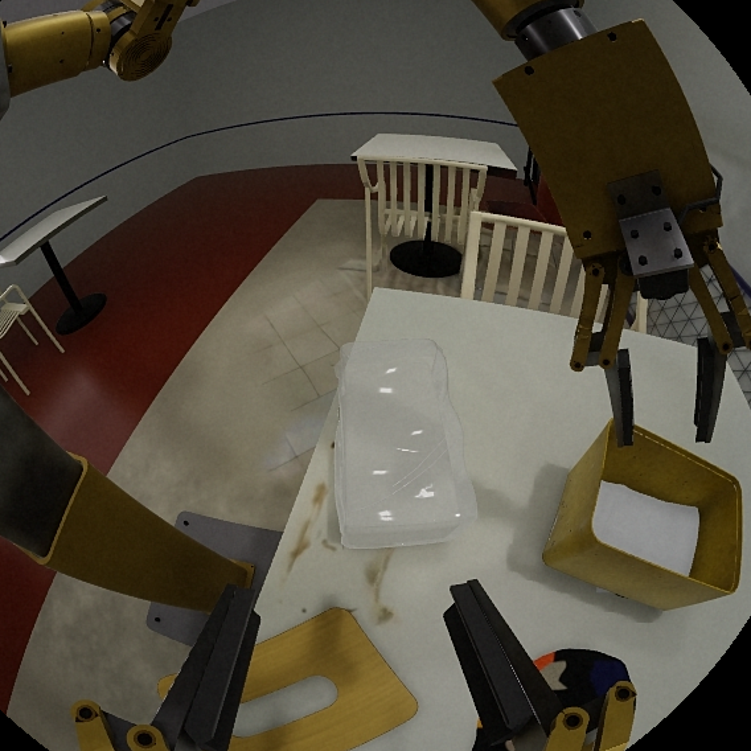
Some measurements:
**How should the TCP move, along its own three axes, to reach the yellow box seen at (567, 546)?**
The TCP reaches the yellow box seen at (567, 546) after a tool-frame translation of 182 millimetres right, 60 millimetres down and 75 millimetres forward.

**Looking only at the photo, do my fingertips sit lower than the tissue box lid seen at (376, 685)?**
No.

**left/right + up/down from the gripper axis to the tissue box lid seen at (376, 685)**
In the plane perpendicular to the gripper's axis, the tool must move to align with the tissue box lid seen at (376, 685) by 25 millimetres right and 173 millimetres down.

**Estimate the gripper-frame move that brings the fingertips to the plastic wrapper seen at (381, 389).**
Measured from the fingertips in the end effector's frame, the plastic wrapper seen at (381, 389) lies 33 millimetres right, 59 millimetres up and 183 millimetres forward.

